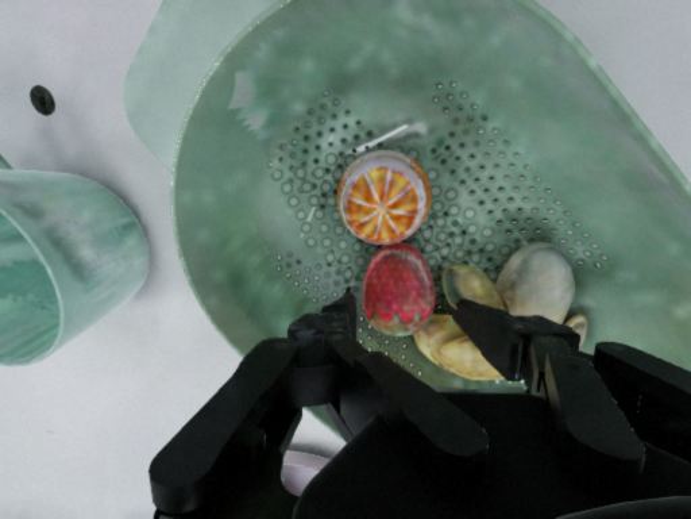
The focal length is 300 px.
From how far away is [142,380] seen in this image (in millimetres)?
301

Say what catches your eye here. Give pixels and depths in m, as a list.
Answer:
- pink red strawberry [405,311]: 0.179 m

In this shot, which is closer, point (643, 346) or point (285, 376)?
point (285, 376)

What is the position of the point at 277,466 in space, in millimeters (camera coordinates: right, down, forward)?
(-15, 45, 64)

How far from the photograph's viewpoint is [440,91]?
0.161m

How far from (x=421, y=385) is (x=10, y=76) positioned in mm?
337

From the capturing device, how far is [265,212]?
19.1 cm

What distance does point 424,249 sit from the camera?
0.696 ft

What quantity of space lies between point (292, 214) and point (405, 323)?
0.104 metres

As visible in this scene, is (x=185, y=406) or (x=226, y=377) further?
(x=185, y=406)

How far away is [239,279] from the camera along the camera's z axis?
0.168 meters

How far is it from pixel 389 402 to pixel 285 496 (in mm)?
27

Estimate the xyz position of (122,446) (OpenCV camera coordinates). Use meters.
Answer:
(-0.257, 0.215, 0.342)

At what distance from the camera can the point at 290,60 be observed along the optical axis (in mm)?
128

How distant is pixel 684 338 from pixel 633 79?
0.465 feet

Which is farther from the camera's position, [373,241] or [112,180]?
[112,180]

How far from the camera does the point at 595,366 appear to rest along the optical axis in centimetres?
9.8

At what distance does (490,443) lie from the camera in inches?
2.43
